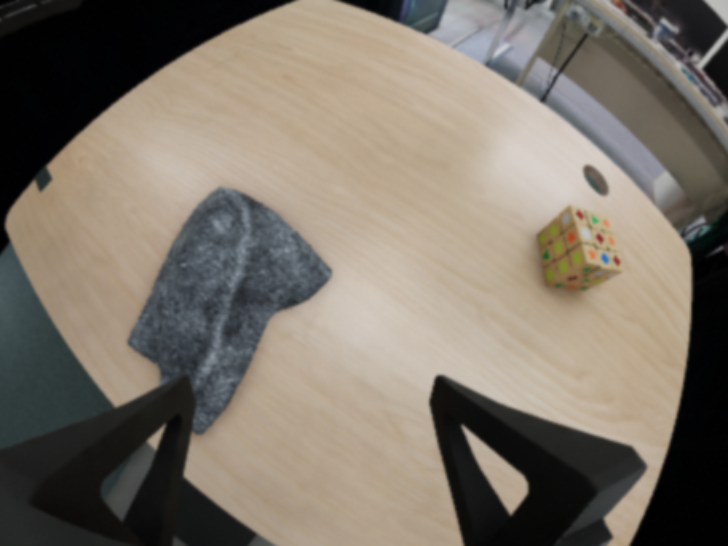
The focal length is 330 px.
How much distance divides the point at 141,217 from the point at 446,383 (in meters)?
0.27

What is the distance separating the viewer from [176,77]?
309 millimetres

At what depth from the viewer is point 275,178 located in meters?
0.27

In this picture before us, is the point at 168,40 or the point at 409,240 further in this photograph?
the point at 168,40

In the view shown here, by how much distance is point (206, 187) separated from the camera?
0.26m

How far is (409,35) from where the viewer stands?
40.5 cm

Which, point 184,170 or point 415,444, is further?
point 184,170

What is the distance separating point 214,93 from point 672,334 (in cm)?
64.0

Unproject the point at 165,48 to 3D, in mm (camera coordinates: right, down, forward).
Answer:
(-795, -924, 933)

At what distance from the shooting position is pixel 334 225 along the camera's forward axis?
0.26 m

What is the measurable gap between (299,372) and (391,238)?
12.8 centimetres

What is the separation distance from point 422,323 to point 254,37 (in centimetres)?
43.1

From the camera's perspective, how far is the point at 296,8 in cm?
40.3

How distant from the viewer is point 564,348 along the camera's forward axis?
0.25 meters

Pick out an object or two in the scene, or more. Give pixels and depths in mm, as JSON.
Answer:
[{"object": "grey cloth", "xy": [235, 241], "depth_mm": 216}, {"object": "wooden puzzle cube", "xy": [583, 241], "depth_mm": 228}]

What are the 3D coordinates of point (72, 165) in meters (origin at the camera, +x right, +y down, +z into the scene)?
(-0.320, -0.123, 0.245)

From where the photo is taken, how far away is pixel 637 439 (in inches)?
9.10

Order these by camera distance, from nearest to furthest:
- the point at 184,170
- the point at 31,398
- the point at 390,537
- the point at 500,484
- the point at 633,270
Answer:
the point at 390,537 → the point at 500,484 → the point at 184,170 → the point at 633,270 → the point at 31,398
